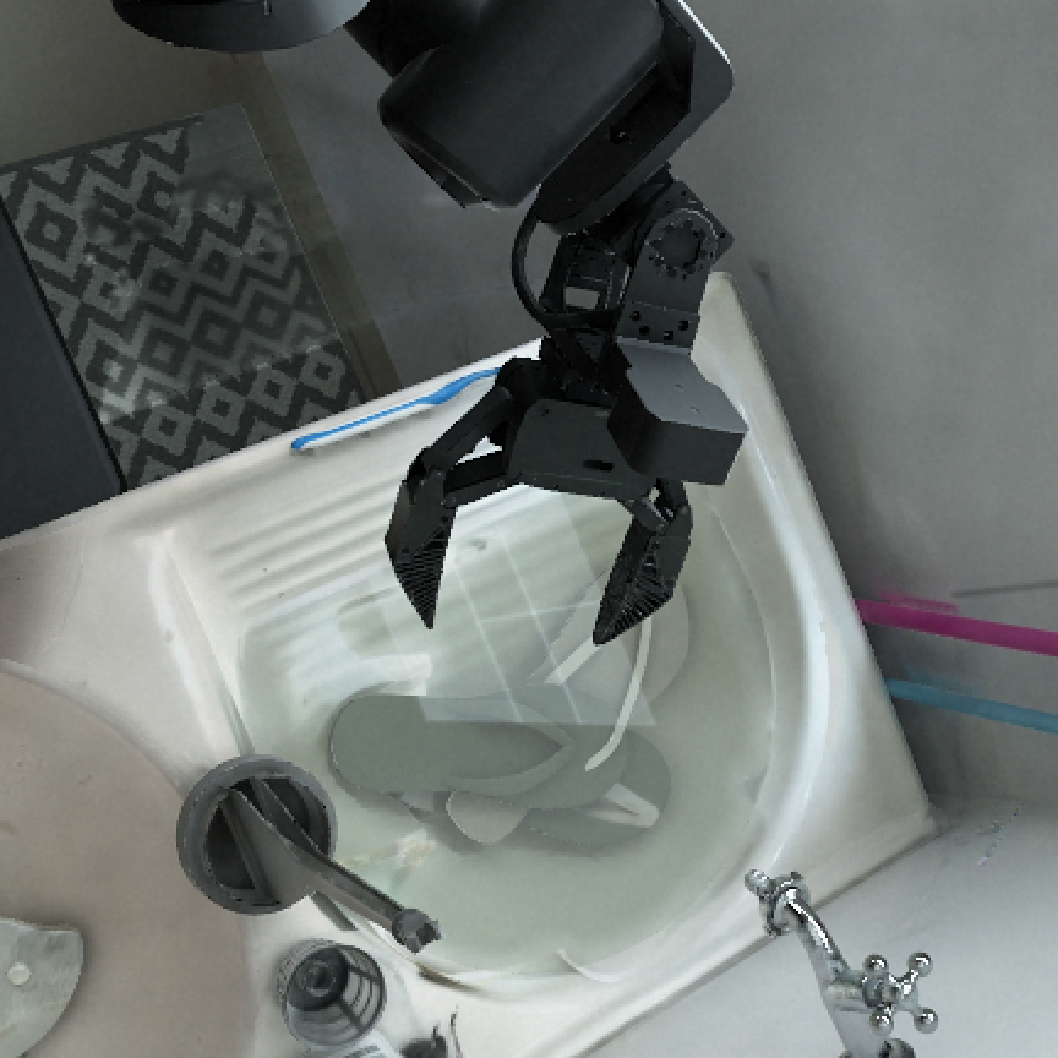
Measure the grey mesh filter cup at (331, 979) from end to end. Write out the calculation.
Actual span ≈ 6.9 cm
Edge pixels: (331, 940), (331, 1050)
Apparent span = 1050 - 940 = 110 px
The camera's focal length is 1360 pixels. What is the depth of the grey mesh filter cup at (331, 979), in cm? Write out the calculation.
Depth = focal length · actual span / apparent span = 1360 · 6.9 / 110 = 85.3 cm
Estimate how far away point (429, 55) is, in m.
0.571
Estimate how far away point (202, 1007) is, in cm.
92.7
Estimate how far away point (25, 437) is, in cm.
140.9
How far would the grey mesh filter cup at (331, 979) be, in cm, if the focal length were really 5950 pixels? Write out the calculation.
Depth = focal length · actual span / apparent span = 5950 · 6.9 / 110 = 373.2 cm
